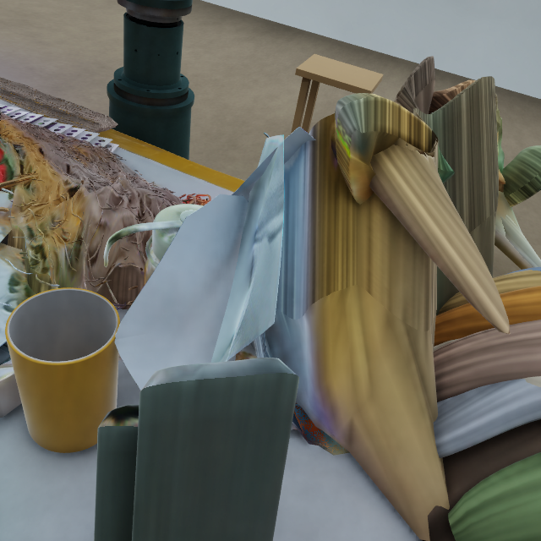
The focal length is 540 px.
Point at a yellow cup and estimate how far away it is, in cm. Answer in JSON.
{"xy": [64, 413], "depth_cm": 42.2}
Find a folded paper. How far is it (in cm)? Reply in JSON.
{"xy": [255, 287], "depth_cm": 34.9}
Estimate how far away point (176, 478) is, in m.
0.294
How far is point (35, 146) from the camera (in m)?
0.775
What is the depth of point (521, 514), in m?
0.386
